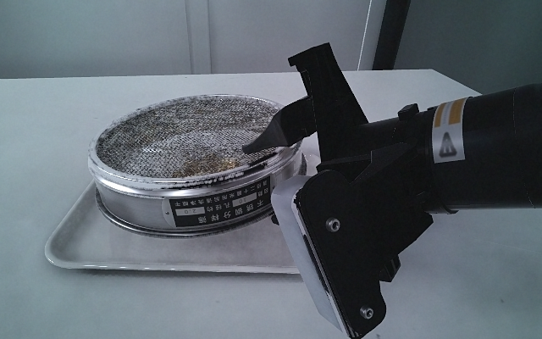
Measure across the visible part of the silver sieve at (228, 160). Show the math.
True size ≈ 16.7 cm
Endpoints: (95, 183), (301, 149)
Apparent size = √((301 − 95)² + (183 − 149)²) = 209 px
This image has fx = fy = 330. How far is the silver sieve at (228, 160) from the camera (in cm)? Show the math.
Distance = focal length × true size / apparent size = 330 × 16.7 / 209 = 26.4 cm
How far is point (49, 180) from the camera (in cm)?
37.2
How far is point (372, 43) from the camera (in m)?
1.235
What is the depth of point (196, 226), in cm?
25.1
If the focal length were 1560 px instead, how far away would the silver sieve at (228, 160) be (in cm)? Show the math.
Distance = focal length × true size / apparent size = 1560 × 16.7 / 209 = 124.7 cm
